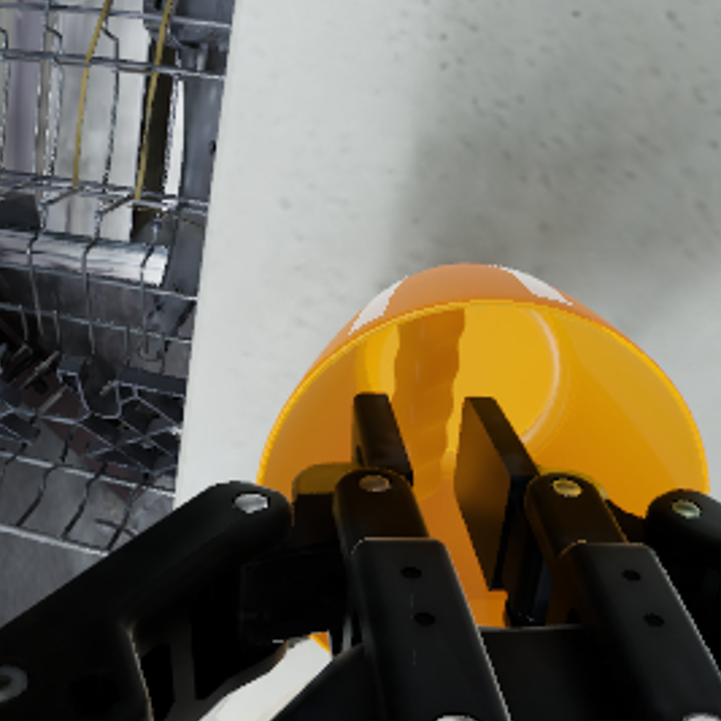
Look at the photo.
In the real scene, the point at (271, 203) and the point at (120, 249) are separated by 725 millimetres, point to point.
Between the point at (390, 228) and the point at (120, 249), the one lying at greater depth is the point at (120, 249).
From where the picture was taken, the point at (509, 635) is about 99 millimetres away.
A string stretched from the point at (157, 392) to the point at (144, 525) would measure 929 millimetres.
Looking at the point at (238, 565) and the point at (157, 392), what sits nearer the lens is the point at (238, 565).
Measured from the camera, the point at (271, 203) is 206 millimetres away.
